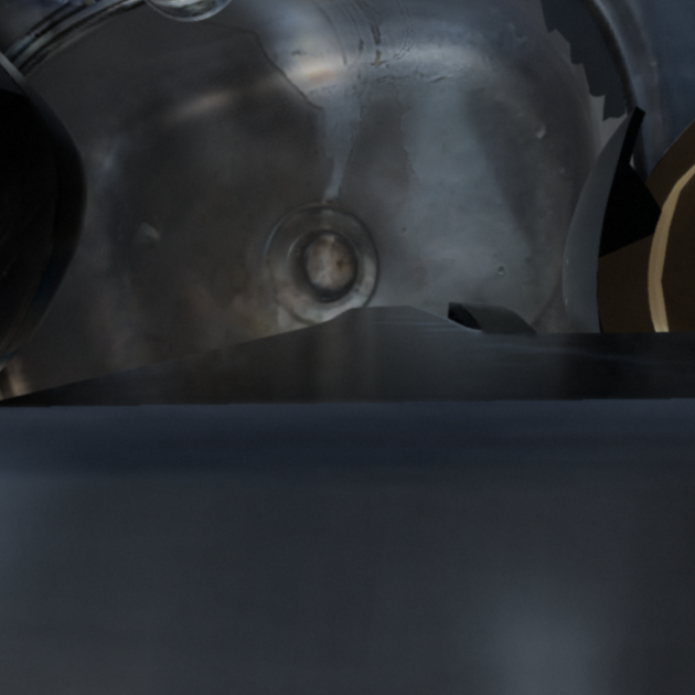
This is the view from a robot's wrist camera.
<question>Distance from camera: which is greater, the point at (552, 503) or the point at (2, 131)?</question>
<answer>point at (2, 131)</answer>
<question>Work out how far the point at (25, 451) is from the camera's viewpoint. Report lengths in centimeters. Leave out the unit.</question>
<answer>2.4</answer>
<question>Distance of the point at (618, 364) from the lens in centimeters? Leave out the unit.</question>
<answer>3.0</answer>
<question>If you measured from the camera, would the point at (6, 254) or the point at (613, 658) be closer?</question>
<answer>point at (613, 658)</answer>
